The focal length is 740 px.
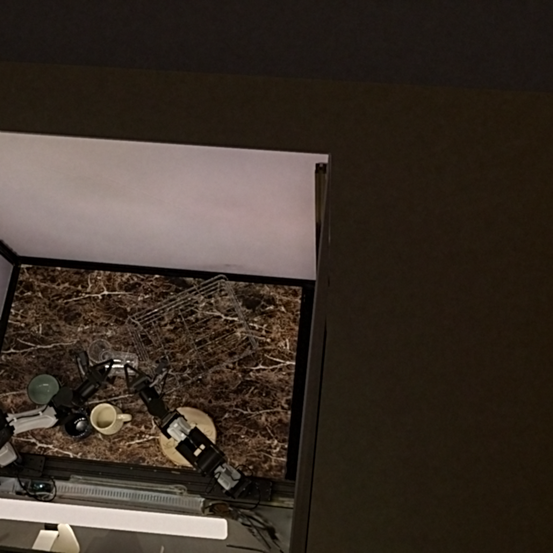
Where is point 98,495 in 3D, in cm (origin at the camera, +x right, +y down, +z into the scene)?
(-61.9, 75.9, 255.2)

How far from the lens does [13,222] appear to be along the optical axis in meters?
2.584

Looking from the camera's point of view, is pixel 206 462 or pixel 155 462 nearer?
pixel 206 462

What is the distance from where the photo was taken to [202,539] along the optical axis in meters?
2.480

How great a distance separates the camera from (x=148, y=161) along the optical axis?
2030mm

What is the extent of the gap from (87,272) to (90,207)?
521 millimetres

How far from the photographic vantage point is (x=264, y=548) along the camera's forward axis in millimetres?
2458

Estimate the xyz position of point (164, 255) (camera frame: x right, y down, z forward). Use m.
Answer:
(-0.413, -0.079, 2.729)

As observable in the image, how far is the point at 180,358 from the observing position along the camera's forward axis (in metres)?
2.704

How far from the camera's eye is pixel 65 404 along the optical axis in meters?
2.333

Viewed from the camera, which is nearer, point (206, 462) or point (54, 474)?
point (206, 462)

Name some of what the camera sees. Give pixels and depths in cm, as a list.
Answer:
- metal wire dish rack (248,352): 258.7 cm
- cream mug (101,416): 264.2 cm

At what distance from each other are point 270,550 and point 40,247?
4.568ft

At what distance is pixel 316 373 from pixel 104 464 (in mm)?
898

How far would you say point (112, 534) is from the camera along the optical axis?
2.505 metres

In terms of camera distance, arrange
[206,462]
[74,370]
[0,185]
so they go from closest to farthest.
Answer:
[206,462]
[0,185]
[74,370]

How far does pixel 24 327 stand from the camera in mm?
2784

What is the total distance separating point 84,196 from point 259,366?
0.872 meters
